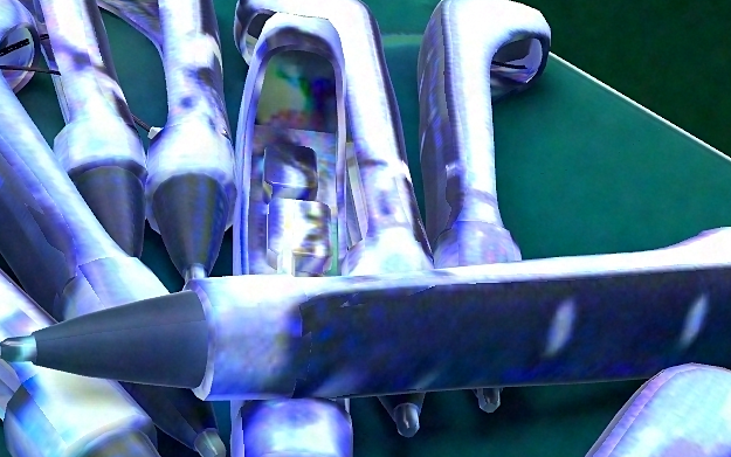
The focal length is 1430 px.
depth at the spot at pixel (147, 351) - 248 mm
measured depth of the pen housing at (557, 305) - 277 mm
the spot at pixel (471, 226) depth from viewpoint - 317 mm
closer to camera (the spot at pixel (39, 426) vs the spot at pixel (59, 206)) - the spot at pixel (39, 426)
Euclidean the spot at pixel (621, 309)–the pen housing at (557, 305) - 15 mm
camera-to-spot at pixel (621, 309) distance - 283 mm
